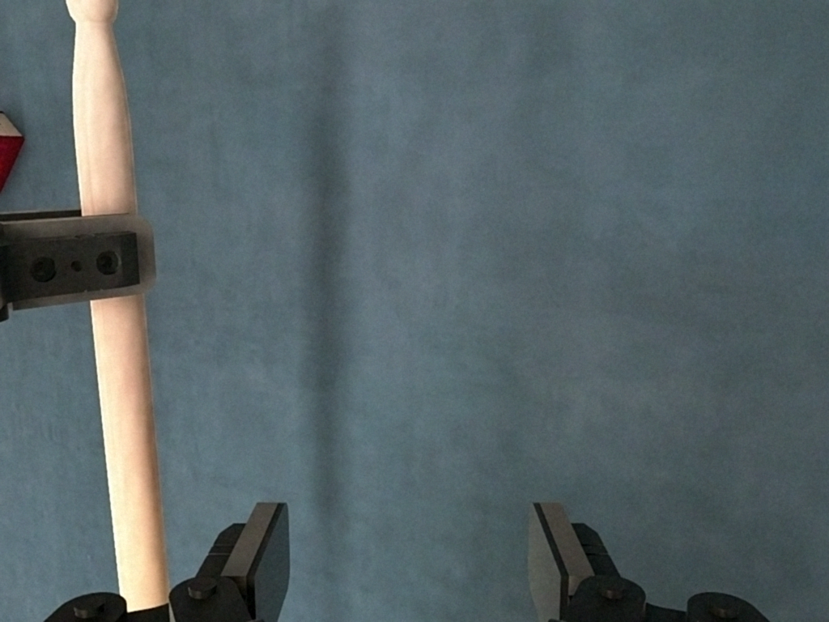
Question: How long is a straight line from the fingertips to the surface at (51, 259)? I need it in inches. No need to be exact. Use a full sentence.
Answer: The surface at (51, 259) lies roughly 4 inches from the fingertips.

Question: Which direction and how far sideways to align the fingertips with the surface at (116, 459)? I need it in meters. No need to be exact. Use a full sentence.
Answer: The left-right offset of the surface at (116, 459) with respect to the end effector is 0.09 meters to the left.

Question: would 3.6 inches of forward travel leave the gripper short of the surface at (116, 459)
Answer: No

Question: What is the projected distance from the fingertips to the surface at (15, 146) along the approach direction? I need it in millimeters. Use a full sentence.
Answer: Counting only the direction the gripper points, the surface at (15, 146) is ahead of the jaw tips by 247 millimeters.

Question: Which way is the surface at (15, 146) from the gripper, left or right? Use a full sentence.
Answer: To line up with the surface at (15, 146), the gripper must shift left.

